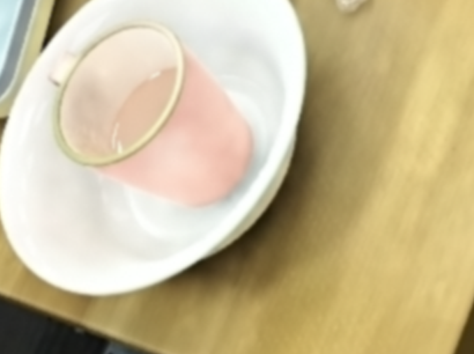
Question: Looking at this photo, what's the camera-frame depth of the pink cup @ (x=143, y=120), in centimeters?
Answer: 48.9 cm

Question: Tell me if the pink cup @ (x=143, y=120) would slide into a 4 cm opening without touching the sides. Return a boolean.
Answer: false

